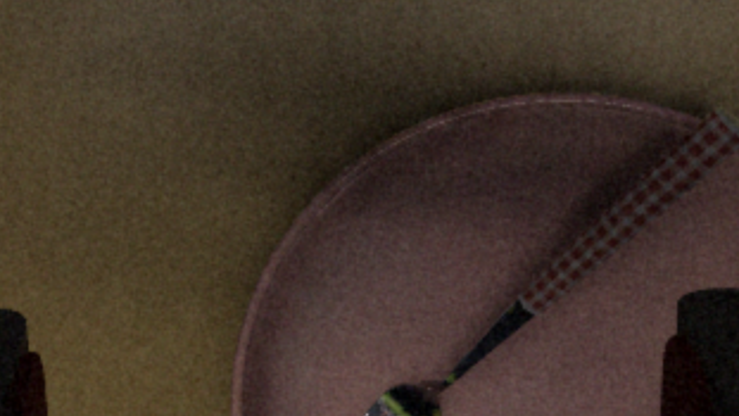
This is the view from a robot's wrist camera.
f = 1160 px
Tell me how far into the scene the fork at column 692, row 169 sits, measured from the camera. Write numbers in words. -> Three hundred thirty-nine millimetres.
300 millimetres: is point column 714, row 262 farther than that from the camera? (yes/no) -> Yes.
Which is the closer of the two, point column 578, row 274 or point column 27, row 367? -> Point column 27, row 367.
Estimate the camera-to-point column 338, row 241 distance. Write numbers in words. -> Three hundred ninety-two millimetres.
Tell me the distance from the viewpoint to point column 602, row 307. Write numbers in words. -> Three hundred ninety-one millimetres.
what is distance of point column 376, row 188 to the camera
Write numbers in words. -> Three hundred eighty-five millimetres.
